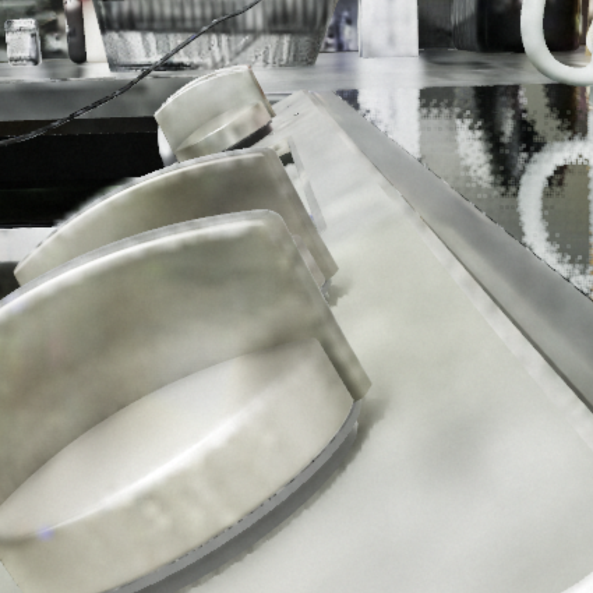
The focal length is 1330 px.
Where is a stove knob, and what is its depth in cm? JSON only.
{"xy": [193, 136], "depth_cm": 64.4}
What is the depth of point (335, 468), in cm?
16.4
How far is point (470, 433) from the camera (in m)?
0.151
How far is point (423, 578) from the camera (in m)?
0.124
